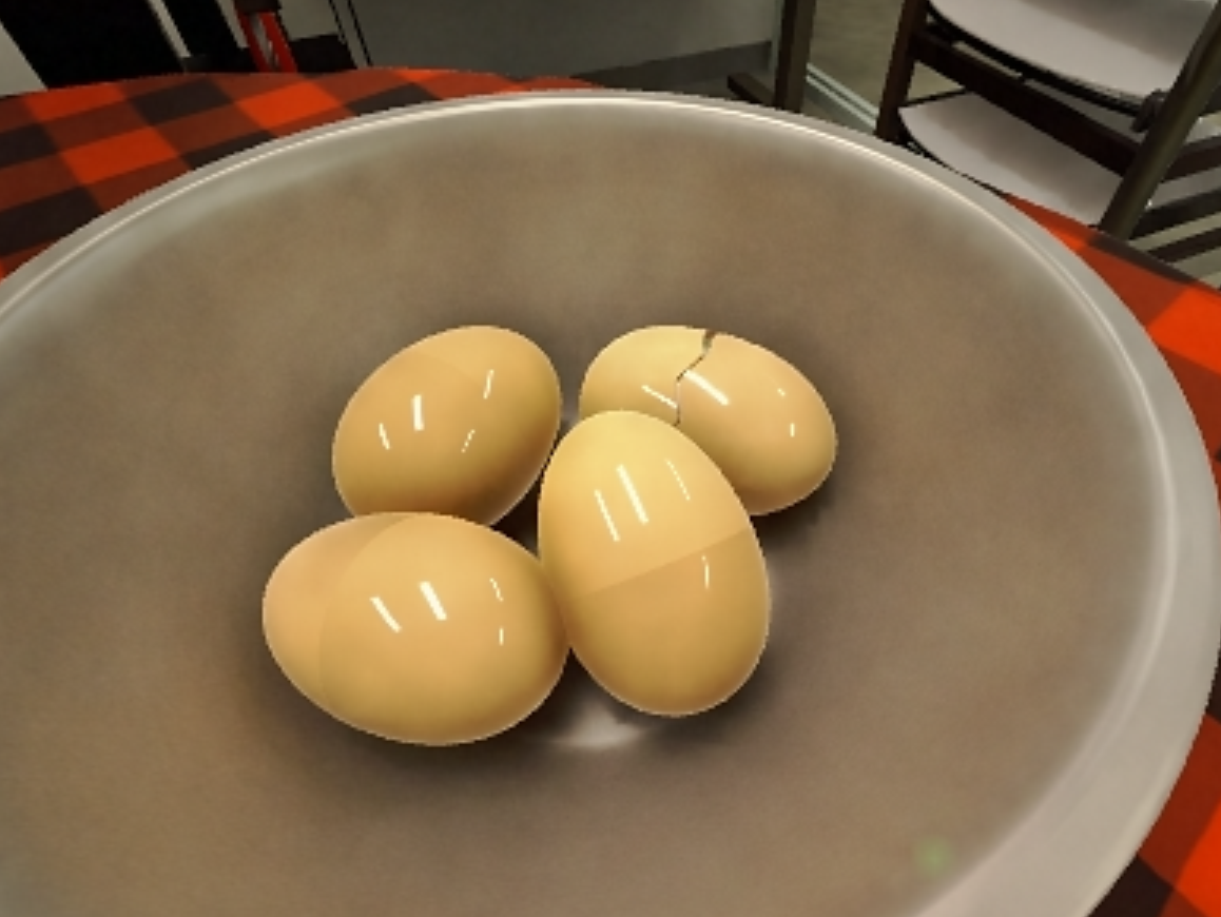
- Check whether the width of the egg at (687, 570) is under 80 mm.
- Yes.
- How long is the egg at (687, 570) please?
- About 60 mm.
